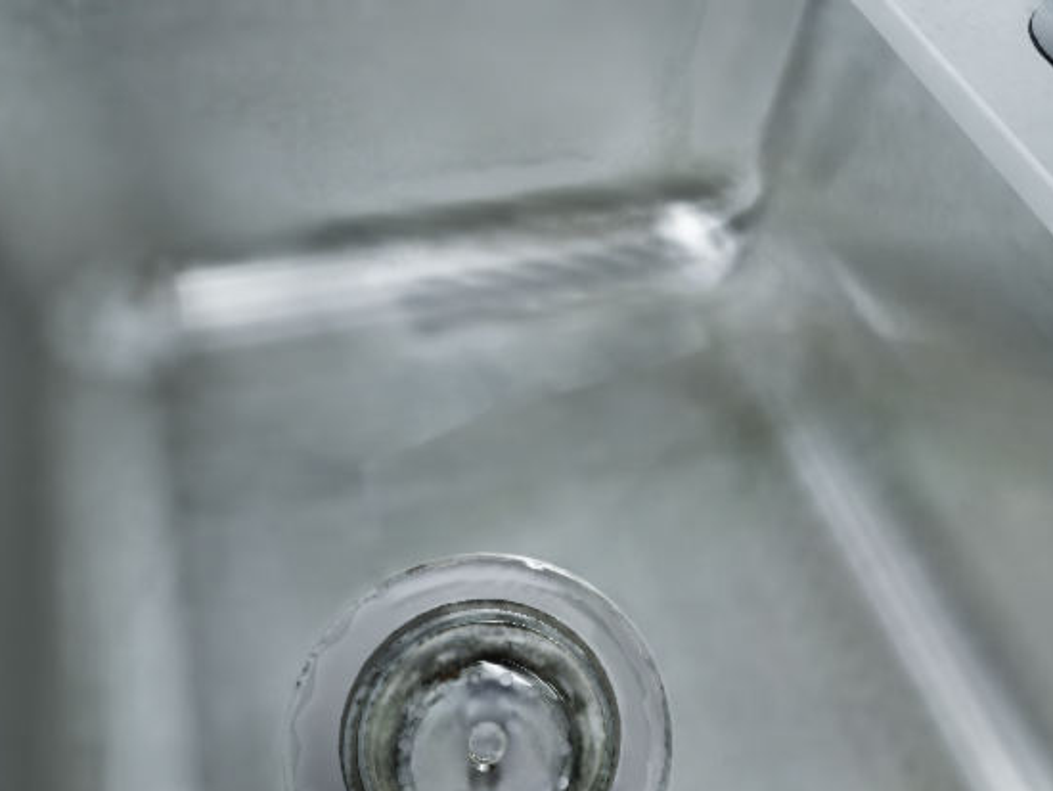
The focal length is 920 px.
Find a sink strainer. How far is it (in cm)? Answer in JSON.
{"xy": [464, 753], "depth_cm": 30.5}
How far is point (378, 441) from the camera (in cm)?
33.8
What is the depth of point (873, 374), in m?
0.346
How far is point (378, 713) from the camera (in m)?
0.290
